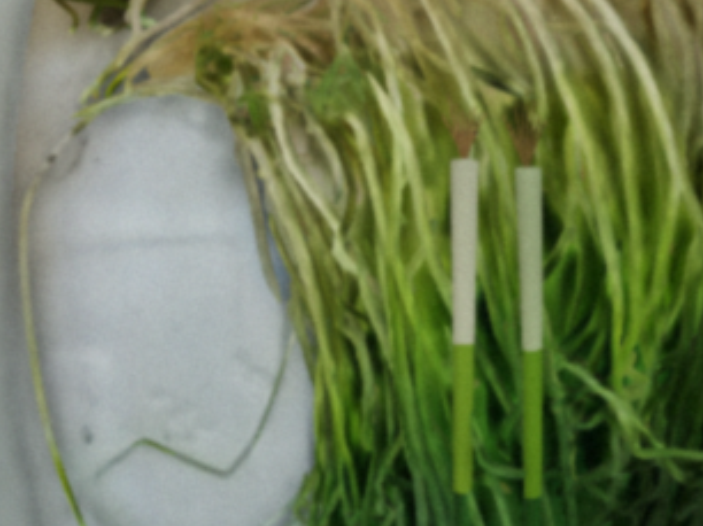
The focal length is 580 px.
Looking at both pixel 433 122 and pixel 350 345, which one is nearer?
pixel 433 122

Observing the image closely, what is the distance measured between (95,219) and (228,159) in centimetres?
7.7

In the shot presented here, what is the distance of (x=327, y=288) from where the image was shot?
248 millimetres

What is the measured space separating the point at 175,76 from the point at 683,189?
0.225m

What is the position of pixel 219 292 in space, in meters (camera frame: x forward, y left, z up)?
(0.268, 0.061, -0.012)

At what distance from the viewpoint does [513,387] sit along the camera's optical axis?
19.3cm

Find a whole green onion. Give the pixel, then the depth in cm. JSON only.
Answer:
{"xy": [531, 435], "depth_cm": 17.8}

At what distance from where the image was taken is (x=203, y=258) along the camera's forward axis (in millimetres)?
269

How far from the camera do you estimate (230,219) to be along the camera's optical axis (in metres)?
0.266

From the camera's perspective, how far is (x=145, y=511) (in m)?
0.277

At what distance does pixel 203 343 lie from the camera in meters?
0.269

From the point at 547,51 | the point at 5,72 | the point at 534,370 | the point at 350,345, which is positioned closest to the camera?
the point at 534,370

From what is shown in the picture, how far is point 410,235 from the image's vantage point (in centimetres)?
20.8

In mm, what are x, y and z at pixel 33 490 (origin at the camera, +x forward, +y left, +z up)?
(289, 191, -119)

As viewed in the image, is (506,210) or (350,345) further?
(350,345)

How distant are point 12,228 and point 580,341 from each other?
0.945 ft

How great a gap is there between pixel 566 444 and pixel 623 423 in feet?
0.072

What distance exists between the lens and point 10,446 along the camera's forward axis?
0.279m
